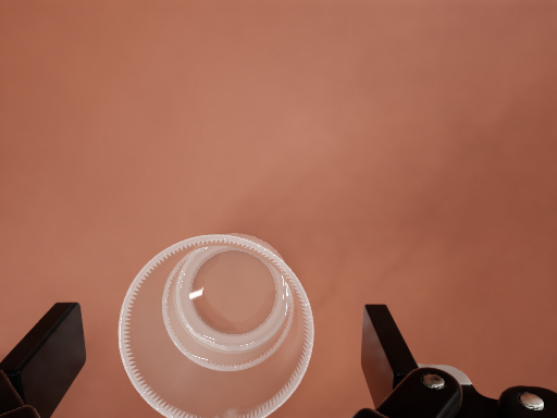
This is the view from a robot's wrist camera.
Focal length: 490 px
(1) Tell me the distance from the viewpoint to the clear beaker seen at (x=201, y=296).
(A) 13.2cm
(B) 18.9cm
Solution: (B) 18.9cm
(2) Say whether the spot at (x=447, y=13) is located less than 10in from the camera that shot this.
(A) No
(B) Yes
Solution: (B) Yes
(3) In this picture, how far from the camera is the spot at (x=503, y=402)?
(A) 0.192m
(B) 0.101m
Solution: (B) 0.101m
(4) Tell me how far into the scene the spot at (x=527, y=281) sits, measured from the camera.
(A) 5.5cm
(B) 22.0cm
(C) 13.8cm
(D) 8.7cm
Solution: (B) 22.0cm
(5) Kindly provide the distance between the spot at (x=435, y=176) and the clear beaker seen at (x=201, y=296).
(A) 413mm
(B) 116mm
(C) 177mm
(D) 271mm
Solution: (B) 116mm
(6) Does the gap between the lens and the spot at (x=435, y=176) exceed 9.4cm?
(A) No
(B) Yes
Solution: (B) Yes
